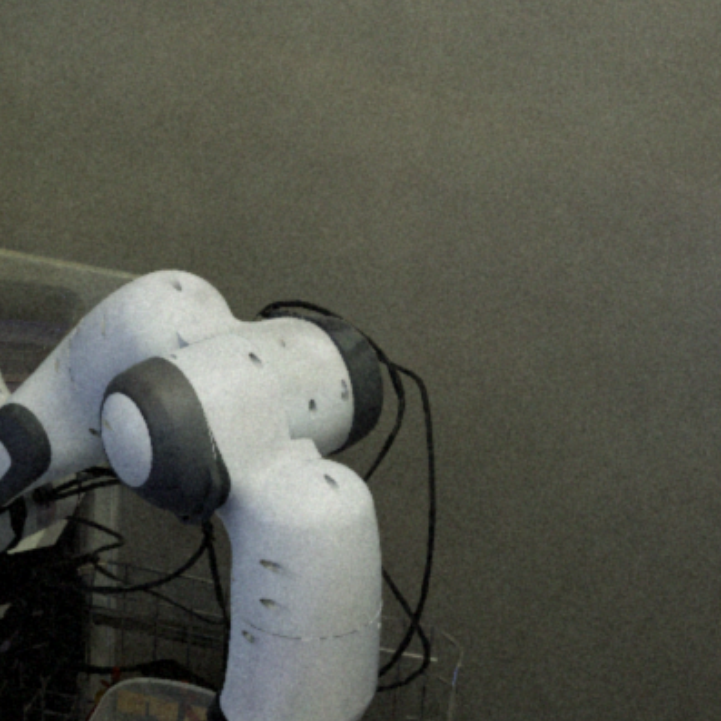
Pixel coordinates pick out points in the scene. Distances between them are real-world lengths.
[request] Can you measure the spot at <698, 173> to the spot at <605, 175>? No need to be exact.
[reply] 0.1 meters
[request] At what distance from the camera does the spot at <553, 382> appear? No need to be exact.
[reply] 2.8 meters
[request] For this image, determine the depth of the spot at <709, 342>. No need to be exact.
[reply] 2.7 meters
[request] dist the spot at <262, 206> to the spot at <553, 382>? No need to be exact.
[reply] 0.4 meters
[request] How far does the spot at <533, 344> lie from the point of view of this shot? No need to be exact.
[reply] 2.7 meters
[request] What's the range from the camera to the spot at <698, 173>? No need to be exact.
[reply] 2.6 meters
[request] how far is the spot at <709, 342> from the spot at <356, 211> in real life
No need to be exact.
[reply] 0.4 meters
